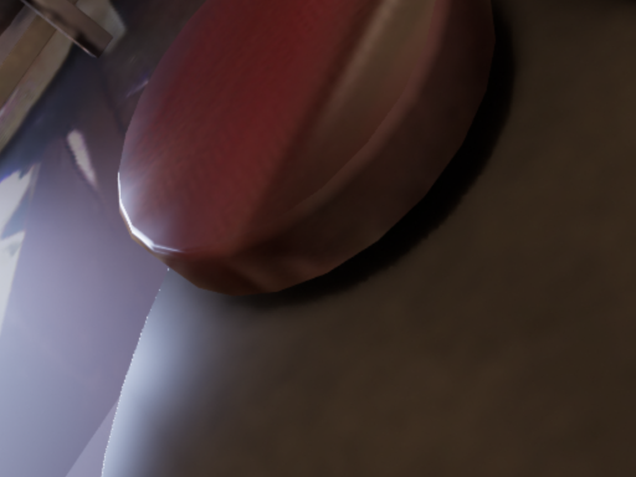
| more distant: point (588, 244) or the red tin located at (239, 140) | The red tin located at (239, 140) |
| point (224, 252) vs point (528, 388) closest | Point (528, 388) |
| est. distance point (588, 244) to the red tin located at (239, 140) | 12 cm |
